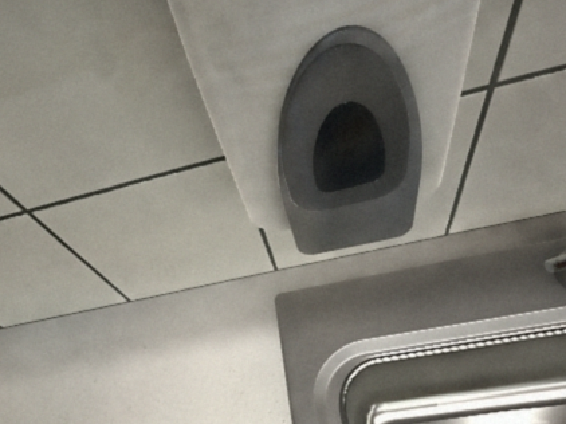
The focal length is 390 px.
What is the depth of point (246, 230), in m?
0.419
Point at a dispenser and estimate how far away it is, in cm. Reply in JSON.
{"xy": [340, 134], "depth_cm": 18.3}
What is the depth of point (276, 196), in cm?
23.7
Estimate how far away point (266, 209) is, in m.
0.251
